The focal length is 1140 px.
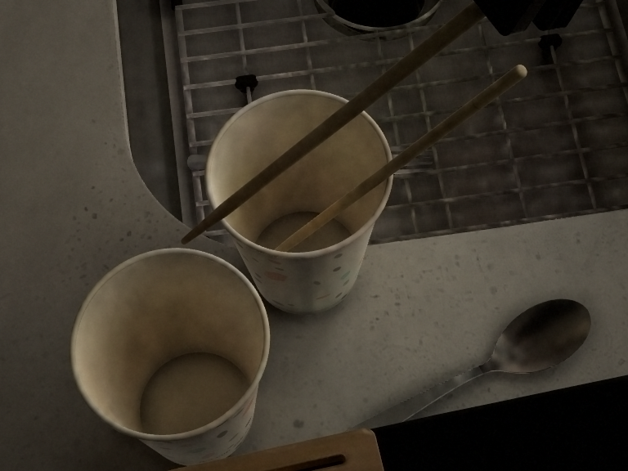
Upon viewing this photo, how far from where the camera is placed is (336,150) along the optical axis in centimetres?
57.8

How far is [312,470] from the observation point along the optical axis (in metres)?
0.39

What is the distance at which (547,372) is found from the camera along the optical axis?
0.60m

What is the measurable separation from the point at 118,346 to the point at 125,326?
11 millimetres

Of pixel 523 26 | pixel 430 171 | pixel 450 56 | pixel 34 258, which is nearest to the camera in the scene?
pixel 523 26

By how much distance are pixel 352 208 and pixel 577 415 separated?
209 millimetres

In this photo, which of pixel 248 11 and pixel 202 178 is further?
pixel 248 11

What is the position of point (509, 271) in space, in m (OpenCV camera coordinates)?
(0.107, 0.020, 0.625)

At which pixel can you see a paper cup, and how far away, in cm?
(158, 379), 59.6 cm

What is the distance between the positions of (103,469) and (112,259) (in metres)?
0.12

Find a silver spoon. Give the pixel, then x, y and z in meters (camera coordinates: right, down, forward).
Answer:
(549, 327), at (0.125, 0.049, 0.603)

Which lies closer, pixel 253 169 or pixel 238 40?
pixel 253 169

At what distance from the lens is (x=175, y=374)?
59.7 cm

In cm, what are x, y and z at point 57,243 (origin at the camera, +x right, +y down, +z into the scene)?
(-14.4, 0.4, 63.7)

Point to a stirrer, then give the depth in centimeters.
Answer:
[418, 60], 30.4 centimeters

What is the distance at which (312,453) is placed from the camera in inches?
15.40

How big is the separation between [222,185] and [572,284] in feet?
0.67

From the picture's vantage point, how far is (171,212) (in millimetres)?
864

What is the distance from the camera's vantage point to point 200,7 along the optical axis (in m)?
0.99

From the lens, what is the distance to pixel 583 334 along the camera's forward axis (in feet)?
1.95

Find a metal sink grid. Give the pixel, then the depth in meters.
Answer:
(546, 40), 0.939 meters
